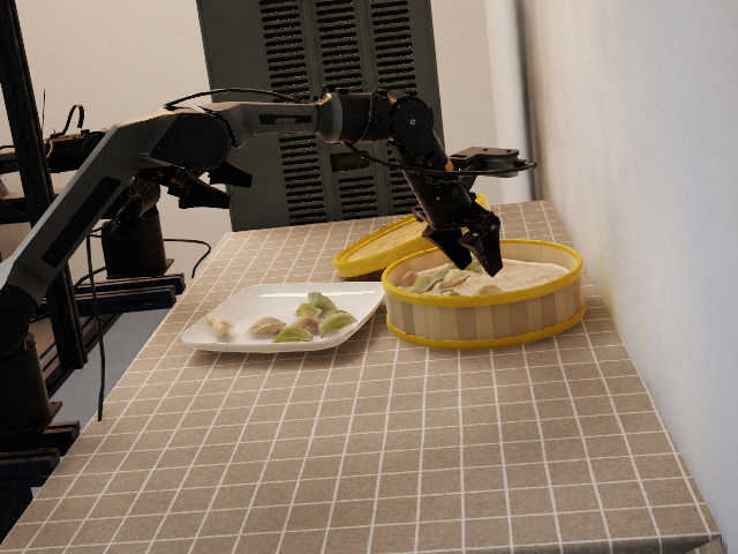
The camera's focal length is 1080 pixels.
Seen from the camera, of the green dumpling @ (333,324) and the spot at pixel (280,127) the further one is the green dumpling @ (333,324).
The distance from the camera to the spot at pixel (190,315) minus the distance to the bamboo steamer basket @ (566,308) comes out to 0.25 meters.
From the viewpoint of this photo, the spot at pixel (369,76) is 2.05 meters away.
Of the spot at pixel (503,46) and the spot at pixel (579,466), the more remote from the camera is the spot at pixel (503,46).
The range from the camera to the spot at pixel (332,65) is 2.05 meters.
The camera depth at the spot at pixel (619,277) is 1.30 meters.
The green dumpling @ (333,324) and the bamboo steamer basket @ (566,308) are 0.31 meters apart.
